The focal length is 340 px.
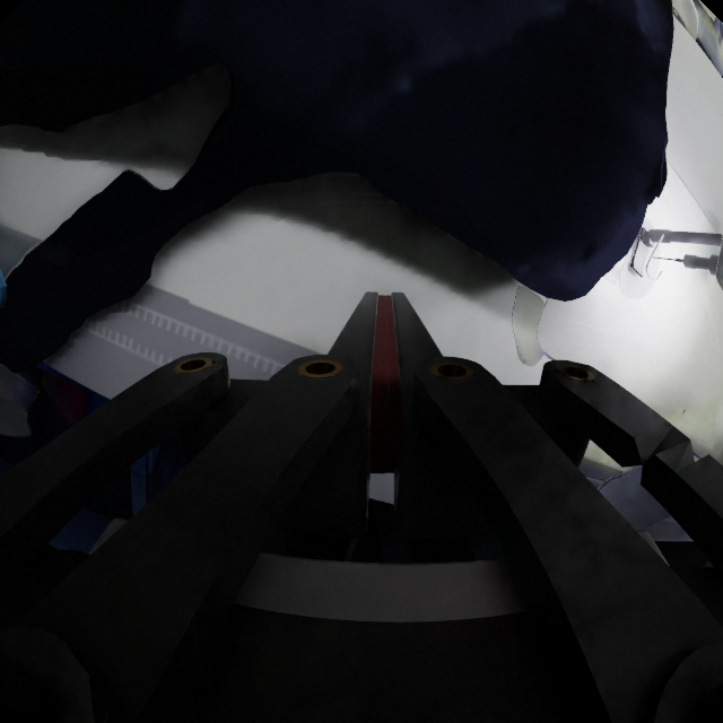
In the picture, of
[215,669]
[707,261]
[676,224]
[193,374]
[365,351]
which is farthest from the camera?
[676,224]

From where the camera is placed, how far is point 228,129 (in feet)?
0.343

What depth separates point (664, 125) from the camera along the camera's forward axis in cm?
10.5

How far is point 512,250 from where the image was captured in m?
0.129

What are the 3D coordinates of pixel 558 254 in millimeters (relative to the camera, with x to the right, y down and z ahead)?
(87, -47, 128)

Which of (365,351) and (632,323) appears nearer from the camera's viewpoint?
(365,351)

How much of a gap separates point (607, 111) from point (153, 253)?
0.228 metres

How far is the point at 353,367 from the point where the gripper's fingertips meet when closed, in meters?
0.079

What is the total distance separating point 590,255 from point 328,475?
0.501 ft

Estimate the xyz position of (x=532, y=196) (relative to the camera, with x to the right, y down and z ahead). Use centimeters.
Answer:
(7.0, -6.8, 11.7)

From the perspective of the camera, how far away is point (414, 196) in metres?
0.120

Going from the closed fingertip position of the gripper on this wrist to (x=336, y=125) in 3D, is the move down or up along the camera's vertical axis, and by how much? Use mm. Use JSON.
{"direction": "up", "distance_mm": 70}

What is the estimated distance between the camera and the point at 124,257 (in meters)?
0.131

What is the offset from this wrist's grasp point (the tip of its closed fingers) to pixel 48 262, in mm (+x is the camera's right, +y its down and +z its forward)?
(-181, -41, 3)

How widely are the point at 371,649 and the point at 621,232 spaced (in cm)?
18.7

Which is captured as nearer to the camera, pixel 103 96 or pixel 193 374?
pixel 193 374

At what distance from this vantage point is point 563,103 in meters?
0.100

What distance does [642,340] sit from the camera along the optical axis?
0.186m

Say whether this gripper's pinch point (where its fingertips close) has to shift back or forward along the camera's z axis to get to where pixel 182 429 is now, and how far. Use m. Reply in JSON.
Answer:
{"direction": "back", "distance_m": 0.078}

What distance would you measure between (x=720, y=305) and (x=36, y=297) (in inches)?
20.70

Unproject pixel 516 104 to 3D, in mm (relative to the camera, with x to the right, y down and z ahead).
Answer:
(63, -103, 100)

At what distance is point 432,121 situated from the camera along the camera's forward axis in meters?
0.102

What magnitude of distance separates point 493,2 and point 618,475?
32.6 cm

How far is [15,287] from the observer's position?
4.98 inches

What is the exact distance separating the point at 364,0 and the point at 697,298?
12.21 inches

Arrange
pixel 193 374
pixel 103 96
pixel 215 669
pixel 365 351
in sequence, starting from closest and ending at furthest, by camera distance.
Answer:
pixel 215 669 < pixel 193 374 < pixel 365 351 < pixel 103 96

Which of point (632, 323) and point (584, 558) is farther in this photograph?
point (632, 323)
